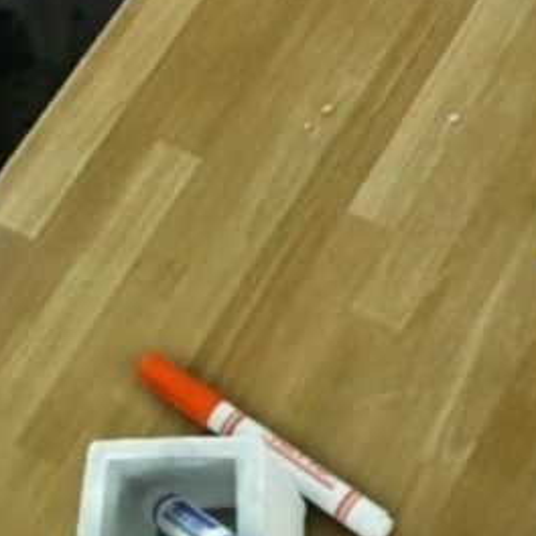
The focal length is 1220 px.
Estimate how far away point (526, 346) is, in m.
0.545
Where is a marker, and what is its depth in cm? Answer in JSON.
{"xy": [222, 419], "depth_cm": 53.8}
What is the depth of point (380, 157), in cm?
59.6
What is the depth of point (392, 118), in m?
0.604
